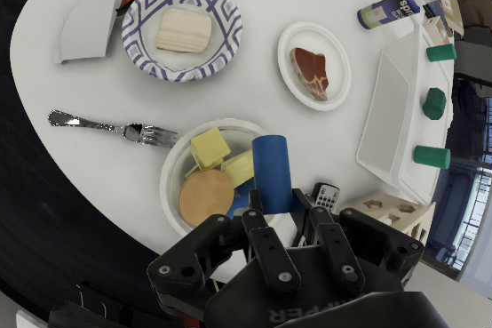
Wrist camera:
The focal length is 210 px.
fingertips to the white small plate at (311, 32) - 28.9 centimeters
finger-to-patterned paper bowl at (149, 5) gap - 27.2 centimeters
the blue spray bottle offset left or right of the jaws - right 26.8 centimeters
TCP correction for the green cylinder at (432, 159) - right 25.6 centimeters and up 2.1 centimeters
wrist image vertical delta from the gripper's centerline to the blue spray bottle - up 27.7 centimeters
